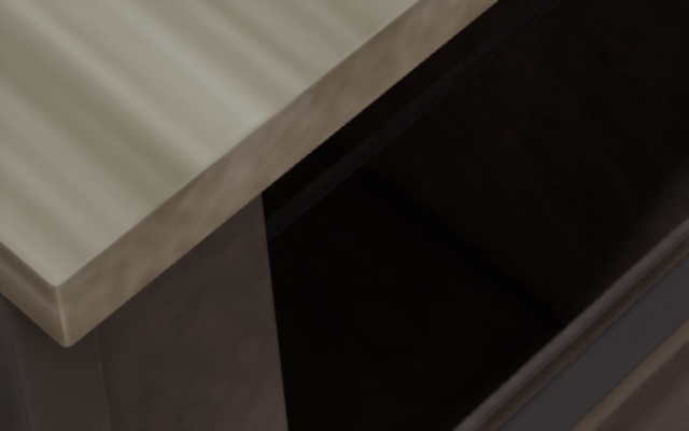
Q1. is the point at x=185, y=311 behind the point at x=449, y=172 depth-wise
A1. No

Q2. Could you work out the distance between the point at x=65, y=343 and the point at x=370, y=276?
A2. 0.510 m

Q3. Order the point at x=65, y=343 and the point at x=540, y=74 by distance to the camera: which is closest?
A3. The point at x=65, y=343

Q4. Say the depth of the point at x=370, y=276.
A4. 0.826 m

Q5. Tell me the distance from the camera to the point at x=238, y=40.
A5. 0.332 m

